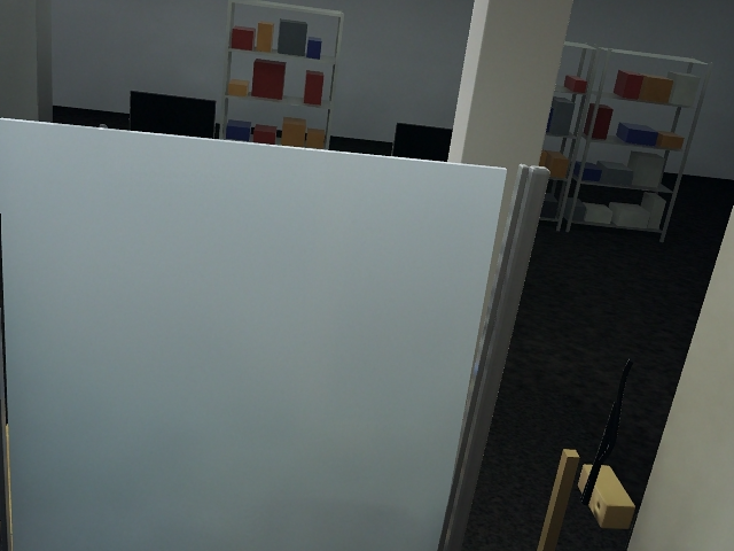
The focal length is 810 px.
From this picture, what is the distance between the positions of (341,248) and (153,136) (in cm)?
41.7

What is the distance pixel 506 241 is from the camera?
1.637 metres

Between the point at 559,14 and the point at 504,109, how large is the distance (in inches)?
10.49

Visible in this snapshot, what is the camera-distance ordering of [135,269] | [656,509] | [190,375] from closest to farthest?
[135,269] → [190,375] → [656,509]

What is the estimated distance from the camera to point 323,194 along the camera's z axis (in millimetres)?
1568

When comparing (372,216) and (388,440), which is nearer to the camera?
(372,216)

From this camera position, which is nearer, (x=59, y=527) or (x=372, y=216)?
(x=372, y=216)

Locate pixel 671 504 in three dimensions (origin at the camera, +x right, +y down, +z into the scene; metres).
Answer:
(0.871, 0.654, 2.315)

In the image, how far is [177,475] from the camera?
1.793m

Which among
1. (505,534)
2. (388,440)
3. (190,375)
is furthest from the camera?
(505,534)

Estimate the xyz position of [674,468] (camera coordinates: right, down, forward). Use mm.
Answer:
(880, 552, 2312)

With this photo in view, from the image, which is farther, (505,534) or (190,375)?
(505,534)

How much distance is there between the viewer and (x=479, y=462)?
185.2 cm

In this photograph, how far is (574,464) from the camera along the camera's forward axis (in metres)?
3.084

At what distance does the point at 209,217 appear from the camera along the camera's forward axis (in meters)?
1.562

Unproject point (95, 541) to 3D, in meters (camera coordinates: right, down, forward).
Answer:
(-0.617, 0.604, 1.840)

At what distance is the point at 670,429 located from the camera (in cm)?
235.5

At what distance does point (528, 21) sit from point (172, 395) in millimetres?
1245

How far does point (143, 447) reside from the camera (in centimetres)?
175.4

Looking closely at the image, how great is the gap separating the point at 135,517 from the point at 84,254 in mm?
641

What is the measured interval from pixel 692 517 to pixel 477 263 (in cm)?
109.4

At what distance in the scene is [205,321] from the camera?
1.650 metres

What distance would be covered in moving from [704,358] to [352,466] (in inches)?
41.22
